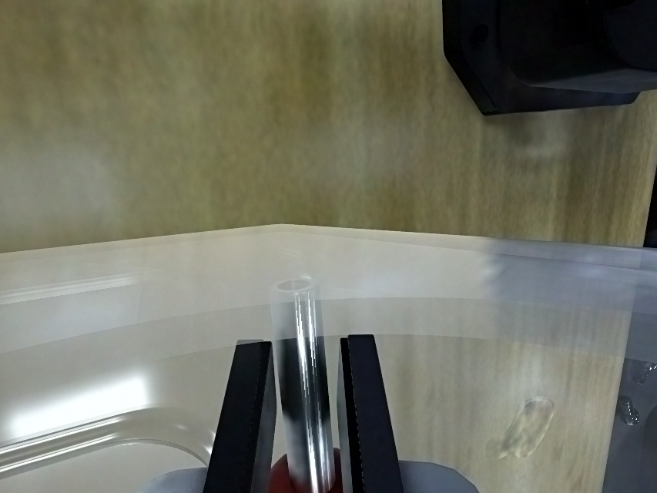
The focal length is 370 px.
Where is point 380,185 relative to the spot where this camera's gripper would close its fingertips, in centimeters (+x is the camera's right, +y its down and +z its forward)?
(1.8, -4.4, 1.7)

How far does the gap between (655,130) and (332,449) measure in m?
0.176

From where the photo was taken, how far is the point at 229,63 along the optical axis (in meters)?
0.076

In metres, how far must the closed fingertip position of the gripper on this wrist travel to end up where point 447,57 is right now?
0.088

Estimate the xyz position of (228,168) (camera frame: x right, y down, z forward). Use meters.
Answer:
(-0.022, -0.017, 0.081)

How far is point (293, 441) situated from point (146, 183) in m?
0.064

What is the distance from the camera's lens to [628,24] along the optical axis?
3.24 inches

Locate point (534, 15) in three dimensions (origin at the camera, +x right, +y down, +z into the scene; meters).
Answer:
(0.048, -0.054, 0.089)

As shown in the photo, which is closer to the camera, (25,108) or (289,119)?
(25,108)

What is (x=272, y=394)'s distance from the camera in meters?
0.077

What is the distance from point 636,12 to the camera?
83mm

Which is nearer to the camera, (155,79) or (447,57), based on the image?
(155,79)

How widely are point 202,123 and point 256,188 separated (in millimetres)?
18

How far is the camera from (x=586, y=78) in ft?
0.314

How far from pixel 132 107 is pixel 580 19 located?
0.094 m

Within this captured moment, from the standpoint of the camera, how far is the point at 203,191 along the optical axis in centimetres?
7.9

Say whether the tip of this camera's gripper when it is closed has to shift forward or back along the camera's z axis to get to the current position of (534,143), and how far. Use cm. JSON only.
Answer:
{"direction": "forward", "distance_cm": 4.1}

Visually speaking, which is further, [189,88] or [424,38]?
[424,38]

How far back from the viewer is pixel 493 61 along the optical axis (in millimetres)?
101

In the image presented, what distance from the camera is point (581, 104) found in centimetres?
12.2

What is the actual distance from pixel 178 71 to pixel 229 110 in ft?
0.039

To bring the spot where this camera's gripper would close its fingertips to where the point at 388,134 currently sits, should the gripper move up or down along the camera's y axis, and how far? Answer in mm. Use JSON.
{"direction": "up", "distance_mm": 57}

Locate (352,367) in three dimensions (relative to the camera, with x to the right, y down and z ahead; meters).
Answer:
(0.004, 0.023, 0.071)

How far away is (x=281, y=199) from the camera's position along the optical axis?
0.088 m
